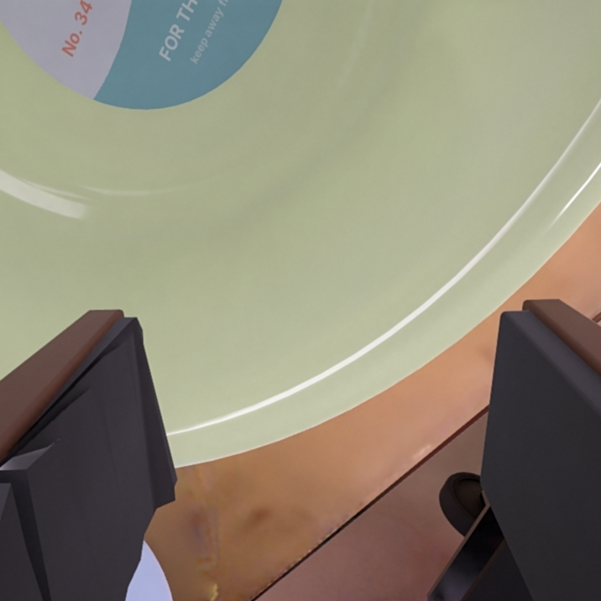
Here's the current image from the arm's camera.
How much must you move, and which ways, to put your fingers on pixel (112, 103) in centimeters? Round it.
9 centimeters left; 4 centimeters up; 20 centimeters forward
Does the end effector have to travel left to line up with pixel (592, 132)? Return a boolean.
false
In the gripper's camera frame: up or down to point at pixel (592, 132)?
up
In gripper-forward terms, how far away is pixel (592, 132) from the tips in centimeters? Round it.
6 centimeters
